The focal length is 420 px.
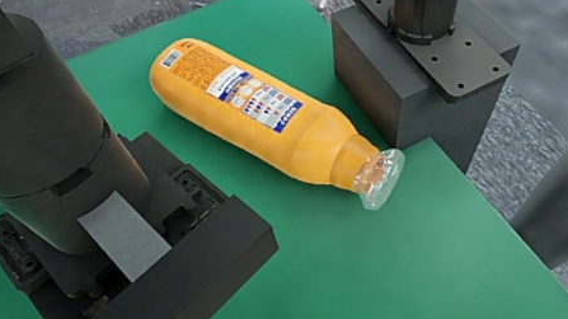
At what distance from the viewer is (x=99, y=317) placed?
0.574 ft

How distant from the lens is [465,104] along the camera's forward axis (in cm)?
44.0

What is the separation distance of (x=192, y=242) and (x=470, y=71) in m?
0.305

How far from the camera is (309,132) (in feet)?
1.318

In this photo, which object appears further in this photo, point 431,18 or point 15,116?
point 431,18

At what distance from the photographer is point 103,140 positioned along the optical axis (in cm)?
20.0

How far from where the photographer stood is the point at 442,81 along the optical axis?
0.372 meters

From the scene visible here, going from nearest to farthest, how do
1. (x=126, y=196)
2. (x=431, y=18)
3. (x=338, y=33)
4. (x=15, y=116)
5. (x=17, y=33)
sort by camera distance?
1. (x=17, y=33)
2. (x=15, y=116)
3. (x=126, y=196)
4. (x=431, y=18)
5. (x=338, y=33)

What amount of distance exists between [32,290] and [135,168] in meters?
0.090

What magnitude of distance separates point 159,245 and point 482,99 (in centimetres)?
38.9

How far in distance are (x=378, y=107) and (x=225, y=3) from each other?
12.66 inches

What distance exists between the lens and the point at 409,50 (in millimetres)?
399

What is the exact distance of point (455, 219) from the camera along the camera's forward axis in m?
0.405

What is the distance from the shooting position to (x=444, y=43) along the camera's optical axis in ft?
1.303

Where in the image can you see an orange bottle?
(306, 146)

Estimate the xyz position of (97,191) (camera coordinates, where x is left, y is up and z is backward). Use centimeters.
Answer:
(8.3, -1.4, -20.2)

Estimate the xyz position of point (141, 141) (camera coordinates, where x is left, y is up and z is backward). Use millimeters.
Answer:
(96, 12, -302)

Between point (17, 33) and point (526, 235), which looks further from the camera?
point (526, 235)
